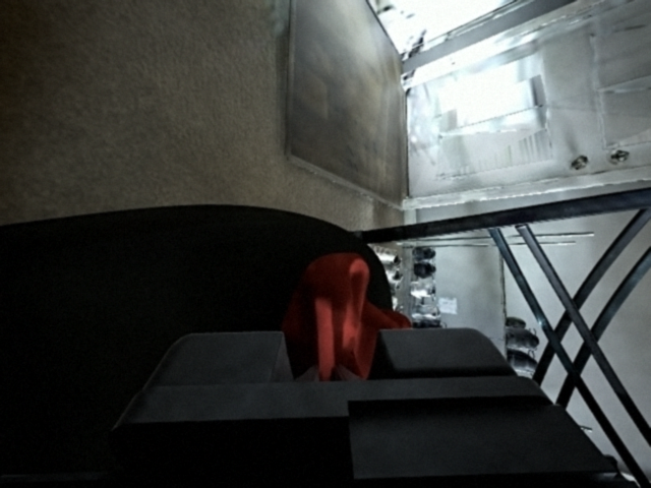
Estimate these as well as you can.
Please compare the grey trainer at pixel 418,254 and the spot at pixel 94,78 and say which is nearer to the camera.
The spot at pixel 94,78.

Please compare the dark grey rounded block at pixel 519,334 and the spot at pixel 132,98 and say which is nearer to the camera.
The spot at pixel 132,98.

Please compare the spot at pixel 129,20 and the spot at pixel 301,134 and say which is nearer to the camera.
The spot at pixel 129,20.

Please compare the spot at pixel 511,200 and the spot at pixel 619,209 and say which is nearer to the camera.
The spot at pixel 619,209.

